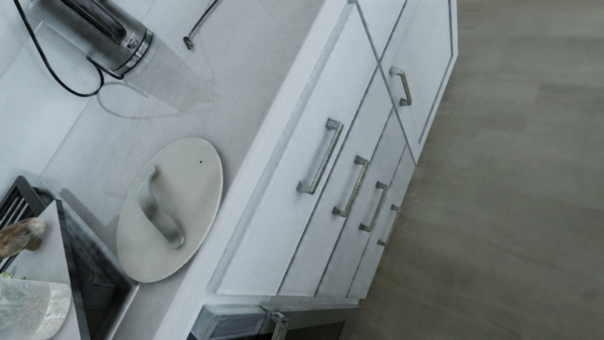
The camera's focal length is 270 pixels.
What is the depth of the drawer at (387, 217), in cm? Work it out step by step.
True size ~ 52.4 cm
Endpoints: (356, 297), (411, 156)
Size in the image = sqrt((411 - 356)**2 + (297 - 156)**2) = 151 px
Depth = focal length * true size / size in the image = 270 * 52.4 / 151 = 93.7 cm
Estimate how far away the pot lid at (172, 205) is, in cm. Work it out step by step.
True size ~ 19.8 cm
Endpoints: (135, 280), (205, 140)
Size in the image = sqrt((205 - 135)**2 + (280 - 140)**2) = 157 px
Depth = focal length * true size / size in the image = 270 * 19.8 / 157 = 34.1 cm
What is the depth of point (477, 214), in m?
1.018
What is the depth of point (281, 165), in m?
0.433
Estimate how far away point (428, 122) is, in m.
1.067
